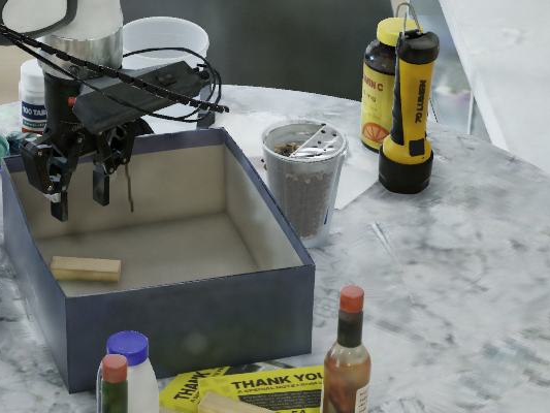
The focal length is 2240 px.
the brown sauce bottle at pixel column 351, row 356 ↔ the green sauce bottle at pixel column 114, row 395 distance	0.3 m.
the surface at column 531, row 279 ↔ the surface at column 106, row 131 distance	0.5 m.
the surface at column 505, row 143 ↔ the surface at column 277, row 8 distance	0.4 m.
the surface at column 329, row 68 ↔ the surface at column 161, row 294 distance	1.1 m.
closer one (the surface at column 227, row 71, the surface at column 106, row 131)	The surface at column 106, row 131.
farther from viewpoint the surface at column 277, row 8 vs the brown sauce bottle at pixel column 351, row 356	The surface at column 277, row 8.
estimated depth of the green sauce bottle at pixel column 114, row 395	2.1 m.
